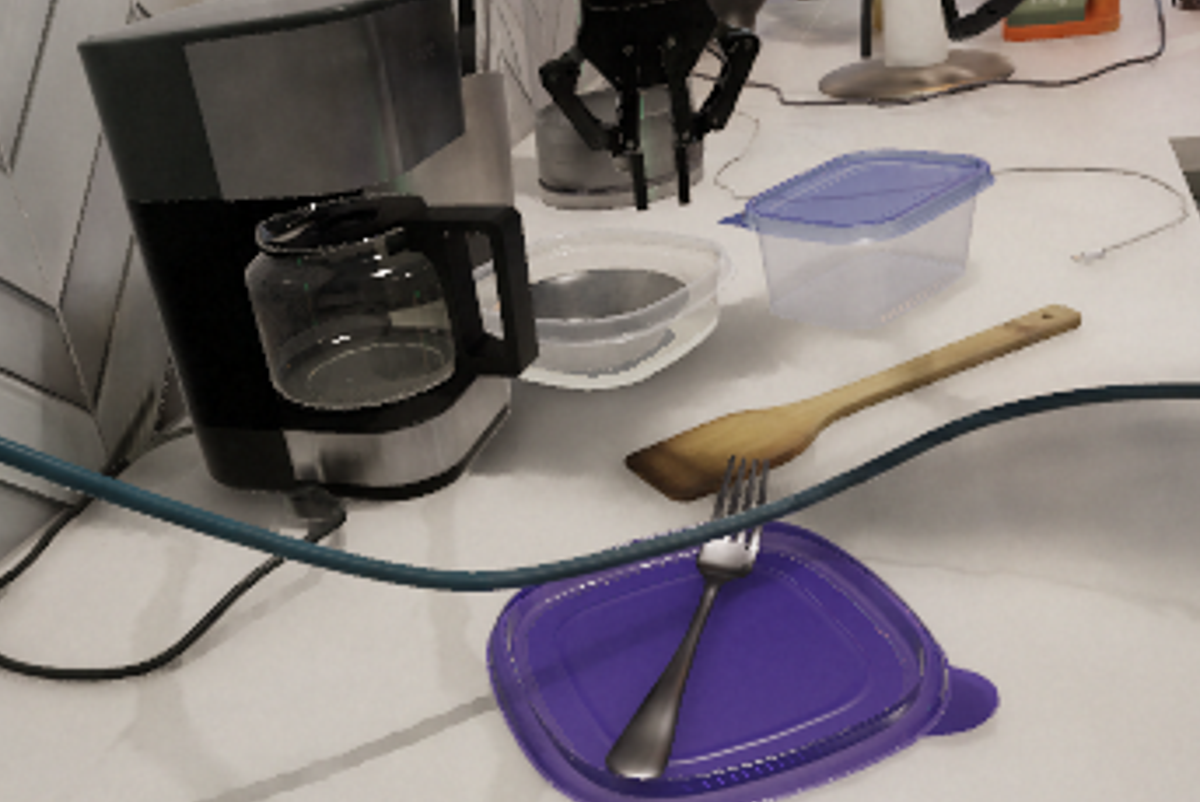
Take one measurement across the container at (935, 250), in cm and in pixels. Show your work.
True size ~ 13.5 cm
Edges: (769, 290), (968, 254)
Size in pixels = sqrt((968 - 769)**2 + (290 - 254)**2) = 202 px
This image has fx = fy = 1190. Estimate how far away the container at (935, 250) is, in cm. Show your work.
Distance = focal length * true size / size in pixels = 1190 * 13.5 / 202 = 79.5 cm
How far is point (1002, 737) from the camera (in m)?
0.427
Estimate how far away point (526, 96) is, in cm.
137.1
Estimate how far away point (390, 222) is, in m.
0.624
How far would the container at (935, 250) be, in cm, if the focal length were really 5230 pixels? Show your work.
Distance = focal length * true size / size in pixels = 5230 * 13.5 / 202 = 349.5 cm
